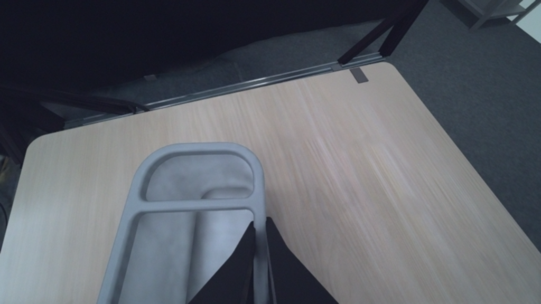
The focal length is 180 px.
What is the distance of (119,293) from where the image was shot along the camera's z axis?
8.8 cm

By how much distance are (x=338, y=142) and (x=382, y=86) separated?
0.485 feet

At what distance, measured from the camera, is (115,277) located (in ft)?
0.28

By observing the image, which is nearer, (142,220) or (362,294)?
(142,220)

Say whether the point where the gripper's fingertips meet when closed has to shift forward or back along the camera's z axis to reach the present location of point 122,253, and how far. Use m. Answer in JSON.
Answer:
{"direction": "back", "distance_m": 0.019}

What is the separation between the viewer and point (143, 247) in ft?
0.37

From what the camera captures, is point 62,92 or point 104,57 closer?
point 62,92

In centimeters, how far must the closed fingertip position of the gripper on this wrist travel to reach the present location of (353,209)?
16.8

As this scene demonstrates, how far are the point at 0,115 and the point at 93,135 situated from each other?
33.97 inches

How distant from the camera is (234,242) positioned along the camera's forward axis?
7.31 inches

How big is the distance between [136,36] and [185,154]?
3.810 ft

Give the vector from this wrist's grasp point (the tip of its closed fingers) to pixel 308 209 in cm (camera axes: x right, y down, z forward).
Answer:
(5.4, 2.8, 12.2)

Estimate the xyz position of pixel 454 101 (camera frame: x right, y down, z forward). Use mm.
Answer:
(1140, -312, 1140)

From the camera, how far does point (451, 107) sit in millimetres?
1120

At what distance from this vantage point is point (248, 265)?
0.217ft

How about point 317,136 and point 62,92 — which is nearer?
point 317,136

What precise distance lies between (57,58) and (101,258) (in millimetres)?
1206

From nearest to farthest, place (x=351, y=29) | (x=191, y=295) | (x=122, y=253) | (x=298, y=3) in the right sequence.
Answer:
(x=122, y=253) → (x=191, y=295) → (x=298, y=3) → (x=351, y=29)

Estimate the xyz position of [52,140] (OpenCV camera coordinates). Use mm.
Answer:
(-308, -16, 259)

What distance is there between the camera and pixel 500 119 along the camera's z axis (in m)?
1.09

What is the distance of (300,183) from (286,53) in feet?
4.12

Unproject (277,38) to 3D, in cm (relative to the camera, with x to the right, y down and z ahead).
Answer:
(4.8, -82.0, 133.2)

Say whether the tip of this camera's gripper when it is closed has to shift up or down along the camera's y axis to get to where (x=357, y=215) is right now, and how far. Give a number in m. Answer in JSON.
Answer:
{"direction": "down", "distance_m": 0.035}

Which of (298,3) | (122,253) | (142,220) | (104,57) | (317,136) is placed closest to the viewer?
(122,253)

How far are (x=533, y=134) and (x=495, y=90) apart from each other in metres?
0.33

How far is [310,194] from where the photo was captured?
240 millimetres

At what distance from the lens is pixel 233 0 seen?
99.2 centimetres
